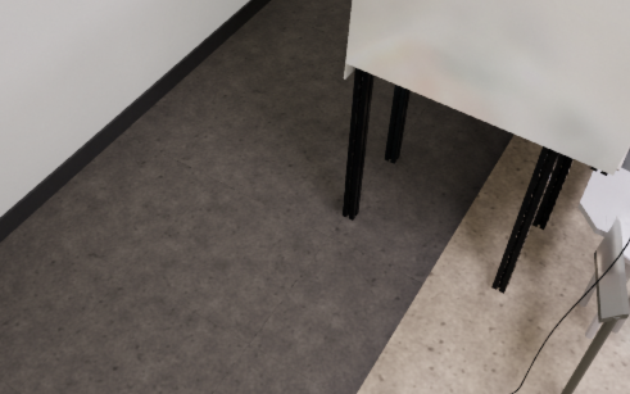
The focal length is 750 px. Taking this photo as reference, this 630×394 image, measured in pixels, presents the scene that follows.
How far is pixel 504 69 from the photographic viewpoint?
170.1 centimetres

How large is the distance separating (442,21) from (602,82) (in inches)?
14.69

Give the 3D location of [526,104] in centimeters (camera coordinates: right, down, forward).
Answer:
(48.9, -21.4, 173.4)

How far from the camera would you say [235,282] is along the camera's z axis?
2276 mm

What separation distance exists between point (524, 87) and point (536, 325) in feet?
2.684

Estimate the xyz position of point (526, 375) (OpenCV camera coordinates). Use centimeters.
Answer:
(56.1, 47.2, 202.2)

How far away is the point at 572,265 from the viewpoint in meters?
2.354

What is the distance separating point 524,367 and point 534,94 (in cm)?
82.7

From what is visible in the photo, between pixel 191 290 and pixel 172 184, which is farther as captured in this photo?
pixel 172 184

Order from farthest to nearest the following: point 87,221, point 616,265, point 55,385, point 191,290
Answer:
point 87,221, point 191,290, point 55,385, point 616,265

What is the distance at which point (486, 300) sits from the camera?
2.260 metres

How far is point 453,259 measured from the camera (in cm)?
235.3

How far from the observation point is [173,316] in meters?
2.196

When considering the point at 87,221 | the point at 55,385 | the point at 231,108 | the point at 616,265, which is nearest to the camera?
the point at 616,265

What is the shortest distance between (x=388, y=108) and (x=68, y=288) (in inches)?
50.97

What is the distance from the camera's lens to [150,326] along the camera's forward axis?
2.172 m

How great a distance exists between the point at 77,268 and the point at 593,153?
1509mm

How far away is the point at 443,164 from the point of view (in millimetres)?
2614

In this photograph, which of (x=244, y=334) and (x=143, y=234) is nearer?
(x=244, y=334)

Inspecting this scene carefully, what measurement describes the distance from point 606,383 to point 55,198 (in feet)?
5.807

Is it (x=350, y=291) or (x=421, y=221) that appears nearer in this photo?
(x=350, y=291)

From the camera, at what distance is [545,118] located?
68.22 inches

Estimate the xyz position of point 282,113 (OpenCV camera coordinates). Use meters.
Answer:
(-0.118, -0.308, 2.758)
